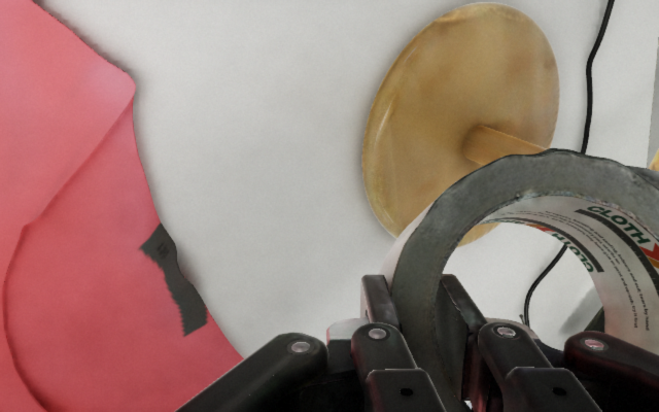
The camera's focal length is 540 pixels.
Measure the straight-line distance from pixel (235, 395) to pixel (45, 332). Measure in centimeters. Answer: About 19 centimeters, straight-line.
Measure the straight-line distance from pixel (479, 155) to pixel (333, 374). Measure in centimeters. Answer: About 24 centimeters, straight-line.
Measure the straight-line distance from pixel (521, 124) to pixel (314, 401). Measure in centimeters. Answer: About 30 centimeters, straight-line.
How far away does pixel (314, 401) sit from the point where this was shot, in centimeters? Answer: Roughly 12 centimeters.
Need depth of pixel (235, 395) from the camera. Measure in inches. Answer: Looks like 4 inches.
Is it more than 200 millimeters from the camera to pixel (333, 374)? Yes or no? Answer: no
